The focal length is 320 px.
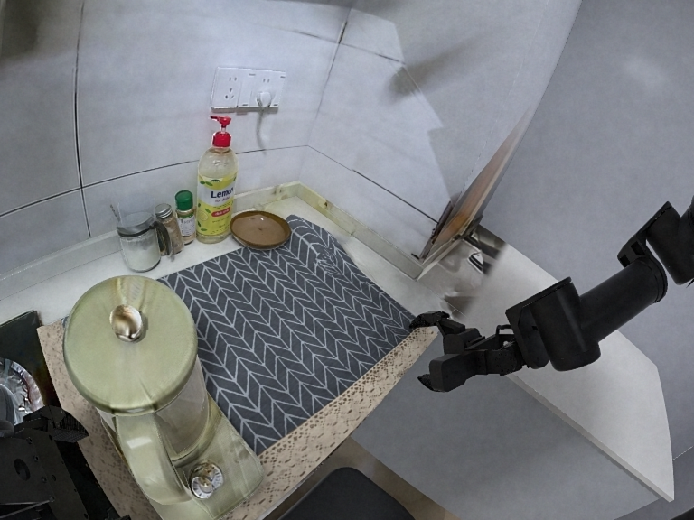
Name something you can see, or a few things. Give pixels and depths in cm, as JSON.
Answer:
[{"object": "yellow dish soap bottle", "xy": [210, 176], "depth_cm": 53.7}, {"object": "brown shallow bowl", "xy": [248, 229], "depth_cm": 71.1}, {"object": "glass jar", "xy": [137, 252], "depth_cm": 48.7}, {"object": "pale green kettle", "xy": [128, 344], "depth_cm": 20.6}]

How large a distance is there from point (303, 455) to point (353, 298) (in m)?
0.342

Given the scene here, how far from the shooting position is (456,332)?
0.524m

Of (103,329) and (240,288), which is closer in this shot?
(103,329)

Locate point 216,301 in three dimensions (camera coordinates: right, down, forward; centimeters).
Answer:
(-23.2, 7.5, 52.5)

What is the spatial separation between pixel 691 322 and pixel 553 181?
2.864ft

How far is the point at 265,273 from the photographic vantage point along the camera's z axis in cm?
62.1

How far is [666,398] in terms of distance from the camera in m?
0.806

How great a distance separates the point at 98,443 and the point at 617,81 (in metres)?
1.580

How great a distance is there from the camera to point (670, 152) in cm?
63.4

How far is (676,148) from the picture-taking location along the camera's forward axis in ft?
2.006

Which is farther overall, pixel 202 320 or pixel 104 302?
pixel 202 320

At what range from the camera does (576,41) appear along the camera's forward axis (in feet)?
2.333

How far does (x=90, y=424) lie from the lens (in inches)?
10.99

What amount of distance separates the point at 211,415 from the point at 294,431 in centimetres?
11.8

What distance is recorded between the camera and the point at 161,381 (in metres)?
0.201

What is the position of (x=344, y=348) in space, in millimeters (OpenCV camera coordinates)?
(-4, 156, 537)

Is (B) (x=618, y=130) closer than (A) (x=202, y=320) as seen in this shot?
No
